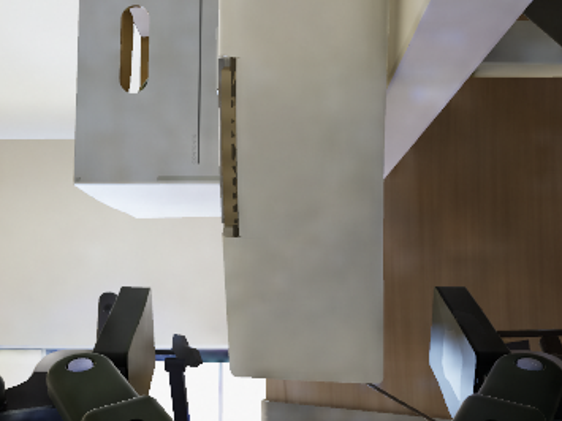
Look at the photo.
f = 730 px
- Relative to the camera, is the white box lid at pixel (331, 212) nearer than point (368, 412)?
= yep
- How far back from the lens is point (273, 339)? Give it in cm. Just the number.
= 19
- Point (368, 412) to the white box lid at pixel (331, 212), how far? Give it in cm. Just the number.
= 121
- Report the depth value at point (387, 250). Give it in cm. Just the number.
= 137
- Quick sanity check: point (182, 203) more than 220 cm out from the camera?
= nope
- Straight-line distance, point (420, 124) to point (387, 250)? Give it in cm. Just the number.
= 116
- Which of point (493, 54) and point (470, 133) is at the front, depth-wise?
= point (493, 54)
